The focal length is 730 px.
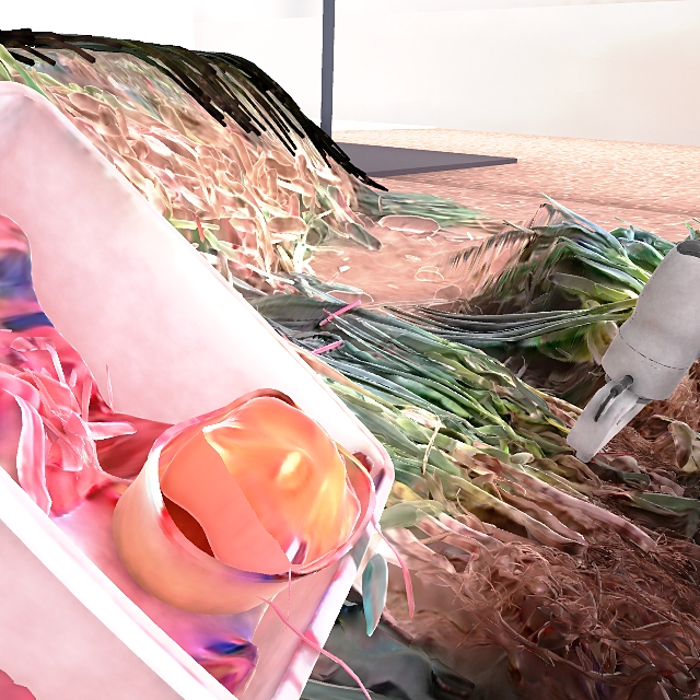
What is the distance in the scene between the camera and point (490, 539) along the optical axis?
838 mm

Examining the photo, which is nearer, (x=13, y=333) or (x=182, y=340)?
(x=13, y=333)

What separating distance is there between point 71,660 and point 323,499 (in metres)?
0.195

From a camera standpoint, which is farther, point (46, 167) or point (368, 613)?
point (46, 167)

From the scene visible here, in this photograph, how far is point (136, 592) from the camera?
52.9 centimetres

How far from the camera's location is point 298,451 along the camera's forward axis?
0.541 metres

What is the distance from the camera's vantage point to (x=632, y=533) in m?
0.906

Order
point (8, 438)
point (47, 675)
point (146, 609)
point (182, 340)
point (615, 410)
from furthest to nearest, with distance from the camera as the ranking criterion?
point (615, 410)
point (182, 340)
point (8, 438)
point (146, 609)
point (47, 675)

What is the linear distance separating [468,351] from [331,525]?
2.782 feet

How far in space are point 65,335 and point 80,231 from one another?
0.402ft

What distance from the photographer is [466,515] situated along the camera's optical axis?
2.990ft

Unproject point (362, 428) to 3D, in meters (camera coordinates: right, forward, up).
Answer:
(0.012, 0.722, -0.078)

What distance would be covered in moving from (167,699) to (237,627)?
0.124 meters

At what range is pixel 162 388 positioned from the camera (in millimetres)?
770

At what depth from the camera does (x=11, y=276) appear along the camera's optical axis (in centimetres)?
69.0

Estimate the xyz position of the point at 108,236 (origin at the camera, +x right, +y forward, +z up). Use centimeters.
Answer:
(-23.8, 71.9, 11.2)

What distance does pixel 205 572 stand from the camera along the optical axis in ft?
1.654
